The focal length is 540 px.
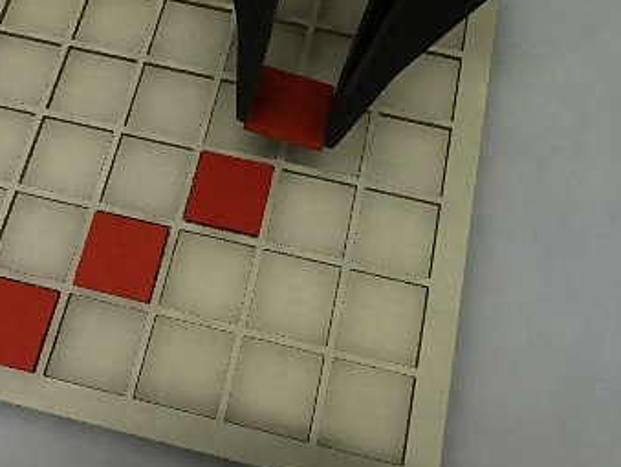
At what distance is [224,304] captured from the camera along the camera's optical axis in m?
0.178

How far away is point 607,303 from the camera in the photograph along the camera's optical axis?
20.0 centimetres

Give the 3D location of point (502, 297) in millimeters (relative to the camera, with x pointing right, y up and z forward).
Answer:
(65, -22, 196)

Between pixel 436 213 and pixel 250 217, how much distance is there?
2.57 inches

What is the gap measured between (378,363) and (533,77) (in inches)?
5.00

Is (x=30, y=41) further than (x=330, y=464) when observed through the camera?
Yes

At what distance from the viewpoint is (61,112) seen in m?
0.183

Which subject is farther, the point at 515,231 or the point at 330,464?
the point at 515,231

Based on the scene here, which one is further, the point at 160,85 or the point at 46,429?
the point at 160,85

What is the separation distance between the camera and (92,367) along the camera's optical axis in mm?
168

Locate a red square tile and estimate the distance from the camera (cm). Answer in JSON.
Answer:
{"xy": [6, 339], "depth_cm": 16.2}

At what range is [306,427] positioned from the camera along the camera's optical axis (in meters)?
0.172

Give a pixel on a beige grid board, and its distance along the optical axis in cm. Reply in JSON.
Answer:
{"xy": [17, 44], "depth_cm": 19.0}

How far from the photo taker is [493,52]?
0.220 m

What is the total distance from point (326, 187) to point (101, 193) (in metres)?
0.079

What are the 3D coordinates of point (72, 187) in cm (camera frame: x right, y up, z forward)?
(-8.4, 1.6, 18.0)

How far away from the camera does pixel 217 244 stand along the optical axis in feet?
0.598

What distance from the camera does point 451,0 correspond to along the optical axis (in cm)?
11.9

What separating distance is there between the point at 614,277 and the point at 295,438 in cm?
12.4
